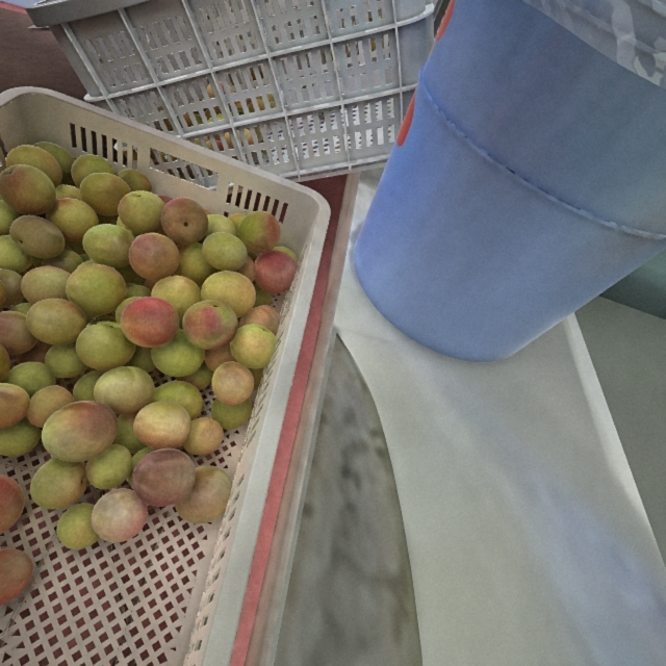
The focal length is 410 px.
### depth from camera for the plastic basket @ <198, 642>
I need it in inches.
11.5

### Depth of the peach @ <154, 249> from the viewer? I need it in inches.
17.8

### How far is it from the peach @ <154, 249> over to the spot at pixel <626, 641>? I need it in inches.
22.6

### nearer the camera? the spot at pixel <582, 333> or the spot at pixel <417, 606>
spot at pixel <417, 606>

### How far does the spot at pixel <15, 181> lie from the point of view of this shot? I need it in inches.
17.1

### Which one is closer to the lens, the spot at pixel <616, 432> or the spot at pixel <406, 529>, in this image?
spot at pixel <406, 529>

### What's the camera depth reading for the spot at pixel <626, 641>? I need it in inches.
13.3

